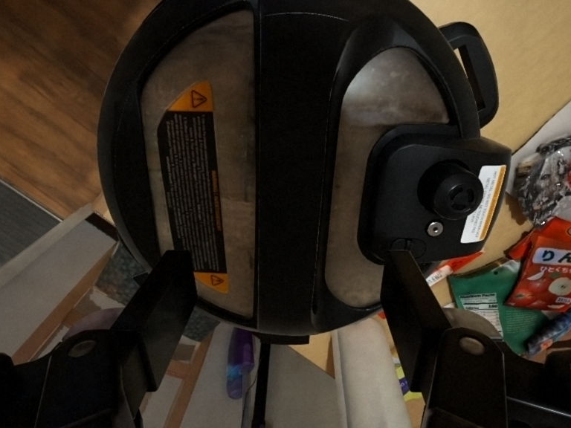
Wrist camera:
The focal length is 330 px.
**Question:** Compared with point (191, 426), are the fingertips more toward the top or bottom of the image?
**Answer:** Top

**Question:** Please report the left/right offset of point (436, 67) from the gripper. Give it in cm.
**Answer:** 8.0 right

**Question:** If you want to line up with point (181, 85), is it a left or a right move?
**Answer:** left

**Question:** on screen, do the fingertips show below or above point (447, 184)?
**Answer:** Below

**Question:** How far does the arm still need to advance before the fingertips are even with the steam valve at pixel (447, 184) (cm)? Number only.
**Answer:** 6.6

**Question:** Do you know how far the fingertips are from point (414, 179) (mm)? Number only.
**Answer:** 110

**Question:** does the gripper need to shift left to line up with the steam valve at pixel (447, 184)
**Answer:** No

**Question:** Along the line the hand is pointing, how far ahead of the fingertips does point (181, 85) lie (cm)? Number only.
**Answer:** 9.7

